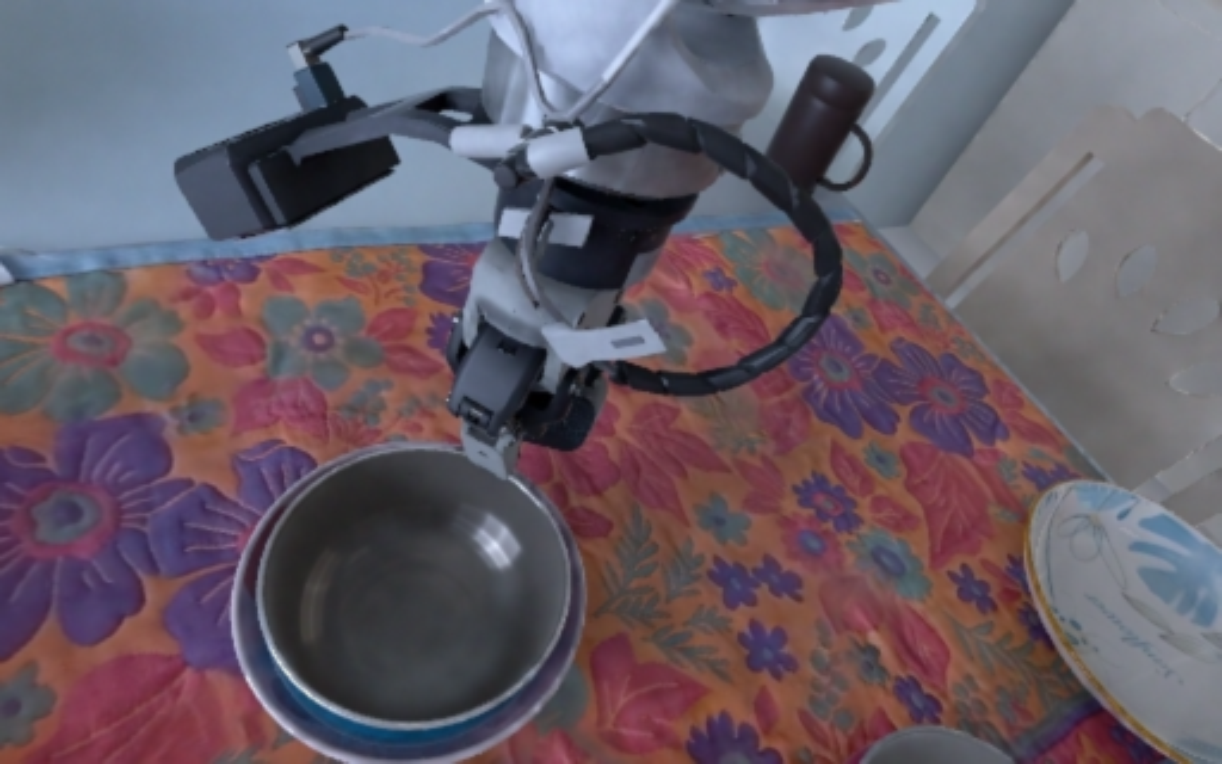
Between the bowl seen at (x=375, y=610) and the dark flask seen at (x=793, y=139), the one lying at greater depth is the dark flask.
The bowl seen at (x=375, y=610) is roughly 12.0 centimeters across.
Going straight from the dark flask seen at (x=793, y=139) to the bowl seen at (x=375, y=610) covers 56.7 centimeters.
